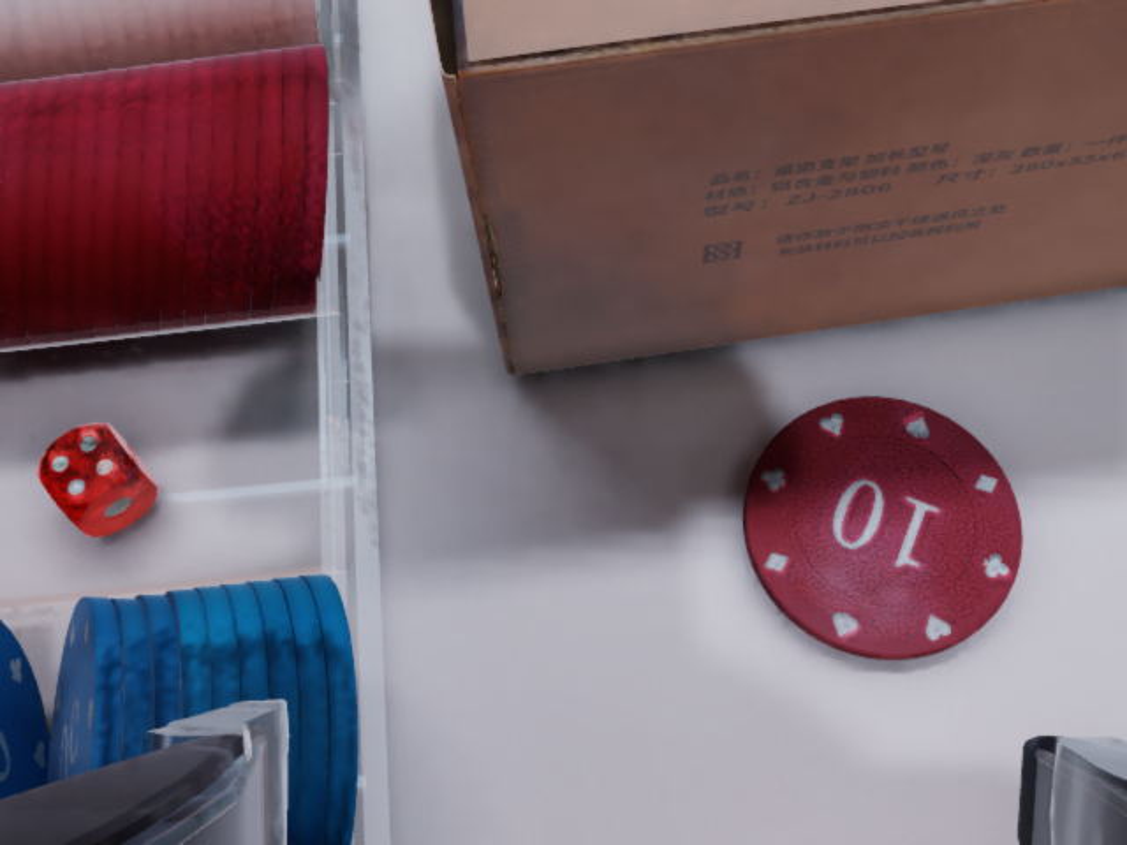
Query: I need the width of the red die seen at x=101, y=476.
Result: 1.2 centimetres
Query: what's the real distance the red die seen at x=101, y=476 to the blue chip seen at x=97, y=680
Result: 4.2 centimetres
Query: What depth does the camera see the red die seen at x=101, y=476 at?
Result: 16.0 centimetres
